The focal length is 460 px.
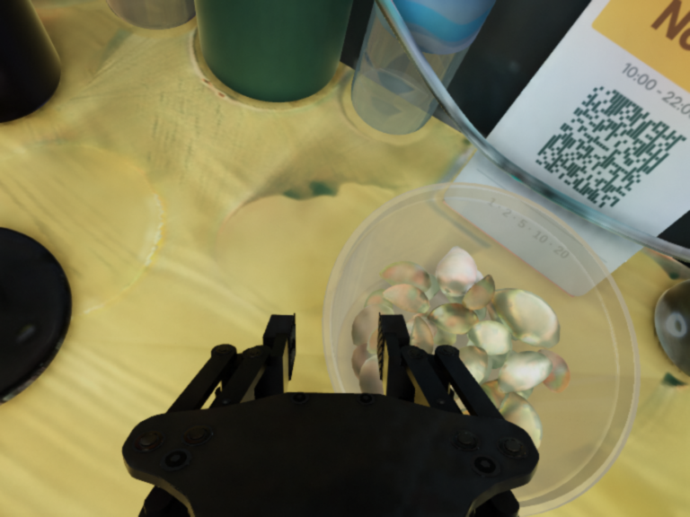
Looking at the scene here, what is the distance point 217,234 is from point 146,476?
191 millimetres

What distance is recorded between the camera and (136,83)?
0.299 m

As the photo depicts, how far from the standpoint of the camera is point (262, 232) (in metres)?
0.277

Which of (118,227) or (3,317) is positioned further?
(118,227)

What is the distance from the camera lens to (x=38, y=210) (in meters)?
0.258

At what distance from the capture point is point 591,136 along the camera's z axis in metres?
0.251

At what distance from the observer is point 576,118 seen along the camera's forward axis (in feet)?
0.821

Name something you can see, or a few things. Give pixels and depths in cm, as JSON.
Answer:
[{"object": "long cable", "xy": [683, 253], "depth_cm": 23.9}]

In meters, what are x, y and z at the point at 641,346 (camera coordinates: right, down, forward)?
(0.190, 0.056, 0.295)

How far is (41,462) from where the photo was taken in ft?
0.706

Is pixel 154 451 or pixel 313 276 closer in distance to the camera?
pixel 154 451

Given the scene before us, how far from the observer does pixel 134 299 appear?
250 mm

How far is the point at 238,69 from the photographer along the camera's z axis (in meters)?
0.287

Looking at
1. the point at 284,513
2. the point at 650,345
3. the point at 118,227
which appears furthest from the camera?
the point at 650,345

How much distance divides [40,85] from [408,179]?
9.02 inches

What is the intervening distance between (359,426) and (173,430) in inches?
1.65

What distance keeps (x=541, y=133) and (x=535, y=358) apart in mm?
128

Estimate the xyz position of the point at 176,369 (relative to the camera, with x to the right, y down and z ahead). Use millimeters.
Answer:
(-88, 58, 241)
